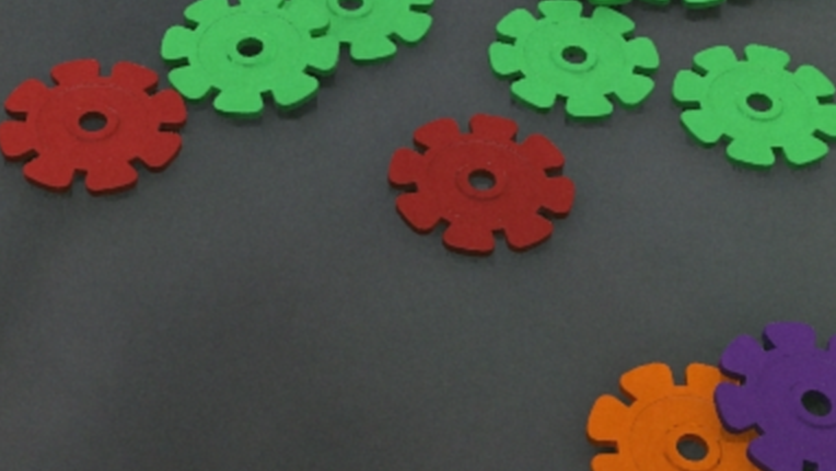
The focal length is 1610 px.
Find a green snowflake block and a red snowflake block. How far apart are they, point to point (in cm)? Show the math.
Green snowflake block: at (248, 90), depth ≈ 28.9 cm
Red snowflake block: at (445, 207), depth ≈ 27.5 cm
Difference in the image plane ≈ 4.1 cm
Depth difference = 28.9 − 27.5 = 1.4 cm
Distance = √(difference in the image plane² + depth difference²) = √(4.1² + 1.4²) = 4.3 cm
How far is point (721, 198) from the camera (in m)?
0.285
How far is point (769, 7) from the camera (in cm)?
32.3
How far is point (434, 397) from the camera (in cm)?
25.0
